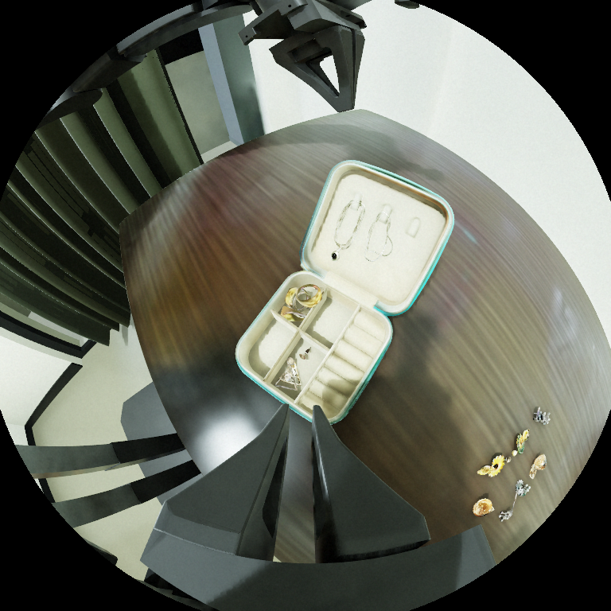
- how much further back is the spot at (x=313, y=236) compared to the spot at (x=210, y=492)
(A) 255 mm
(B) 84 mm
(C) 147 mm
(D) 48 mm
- C
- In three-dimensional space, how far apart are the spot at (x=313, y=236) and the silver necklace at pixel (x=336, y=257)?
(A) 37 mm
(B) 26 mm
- B
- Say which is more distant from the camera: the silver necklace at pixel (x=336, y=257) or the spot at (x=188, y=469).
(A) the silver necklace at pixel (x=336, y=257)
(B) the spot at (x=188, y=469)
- B
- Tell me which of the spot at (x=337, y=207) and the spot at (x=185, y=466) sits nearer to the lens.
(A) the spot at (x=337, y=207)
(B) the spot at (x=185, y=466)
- A
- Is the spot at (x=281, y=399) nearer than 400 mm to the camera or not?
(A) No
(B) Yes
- B
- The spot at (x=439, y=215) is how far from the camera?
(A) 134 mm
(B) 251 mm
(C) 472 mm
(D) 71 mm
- A
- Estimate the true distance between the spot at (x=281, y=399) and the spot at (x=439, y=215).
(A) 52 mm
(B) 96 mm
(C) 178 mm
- C
